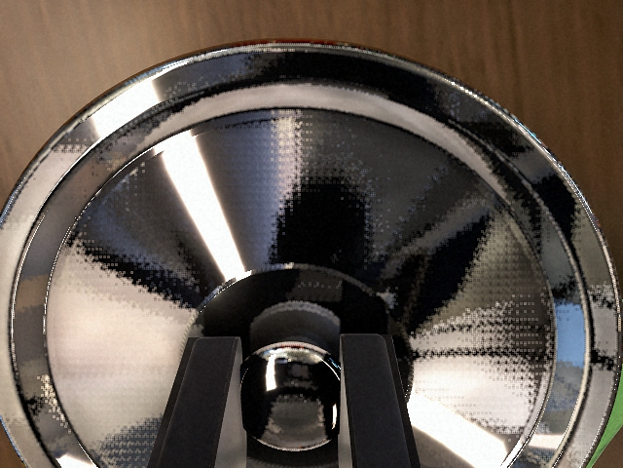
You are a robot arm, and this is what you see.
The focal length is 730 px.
the surface at (212, 210) z distance from camera: 10 centimeters
depth at the surface at (588, 389): 11 centimeters
the surface at (387, 99) range from camera: 10 centimeters
the surface at (281, 95) distance from lens: 10 centimeters
sensor-to-surface at (36, 201) distance: 10 centimeters
distance from camera to the surface at (560, 174): 10 centimeters
depth of the surface at (210, 177): 10 centimeters
